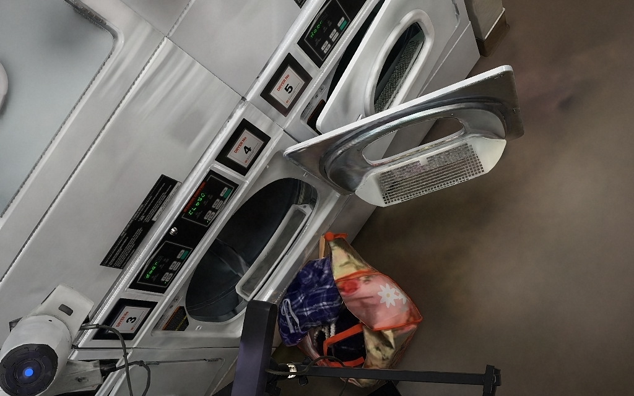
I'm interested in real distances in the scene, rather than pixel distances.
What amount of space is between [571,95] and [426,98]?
1.01m

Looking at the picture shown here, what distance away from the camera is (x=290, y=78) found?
4.293 feet

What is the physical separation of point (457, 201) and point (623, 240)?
56.6 centimetres

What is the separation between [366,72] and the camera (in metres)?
1.47

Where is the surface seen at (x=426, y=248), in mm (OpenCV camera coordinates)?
(417, 193, 2113)

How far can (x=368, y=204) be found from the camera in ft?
6.78

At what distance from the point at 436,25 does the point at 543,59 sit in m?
0.64

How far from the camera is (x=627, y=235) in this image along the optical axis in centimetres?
186.2

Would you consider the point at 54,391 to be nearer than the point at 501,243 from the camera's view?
Yes

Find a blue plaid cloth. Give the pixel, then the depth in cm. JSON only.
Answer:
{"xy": [299, 315], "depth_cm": 191.7}

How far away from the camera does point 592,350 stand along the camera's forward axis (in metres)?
1.82

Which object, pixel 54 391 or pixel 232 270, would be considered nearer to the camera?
pixel 54 391

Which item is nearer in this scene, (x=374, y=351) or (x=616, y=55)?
(x=374, y=351)

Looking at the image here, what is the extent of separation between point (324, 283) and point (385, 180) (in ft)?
1.46

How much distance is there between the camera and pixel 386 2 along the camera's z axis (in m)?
1.41

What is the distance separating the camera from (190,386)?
1.75 m

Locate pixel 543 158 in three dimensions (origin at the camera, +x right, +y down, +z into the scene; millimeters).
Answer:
(829, -146, 2022)

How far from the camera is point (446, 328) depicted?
6.625 ft

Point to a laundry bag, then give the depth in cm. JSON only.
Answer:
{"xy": [373, 304], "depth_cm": 183.7}
